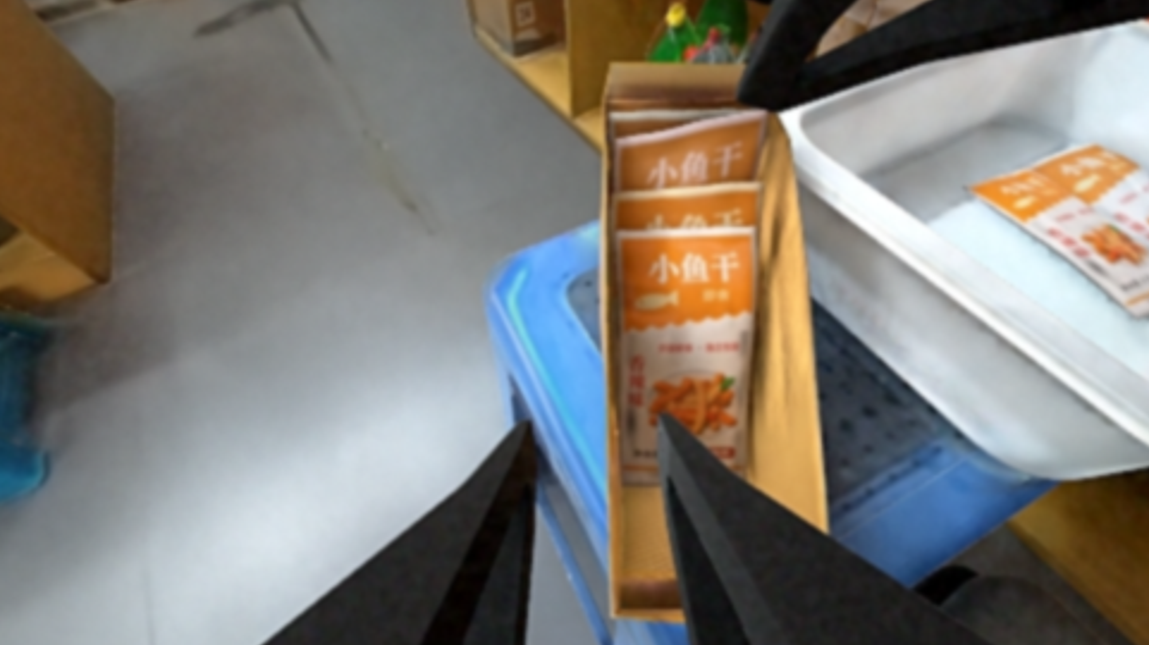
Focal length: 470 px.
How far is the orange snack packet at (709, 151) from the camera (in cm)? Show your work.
Actual span ≈ 6.3 cm
Edge pixels: (614, 166), (764, 144)
Span in the image = √((764 - 614)² + (166 - 144)²) = 152 px
Depth = focal length · actual span / span in the image = 470 · 6.3 / 152 = 19.5 cm
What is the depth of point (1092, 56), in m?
0.331
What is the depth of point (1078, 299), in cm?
26.9
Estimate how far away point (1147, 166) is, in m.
0.328
